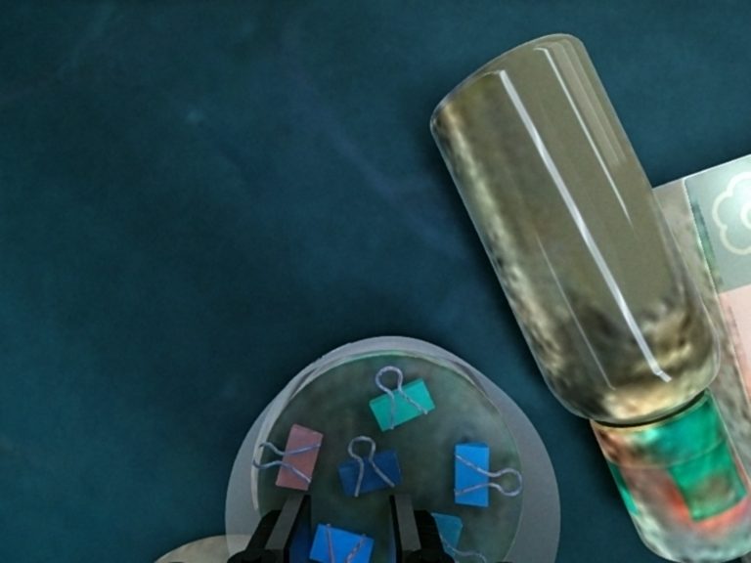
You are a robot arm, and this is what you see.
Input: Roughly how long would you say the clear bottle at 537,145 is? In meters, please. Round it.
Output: 0.13
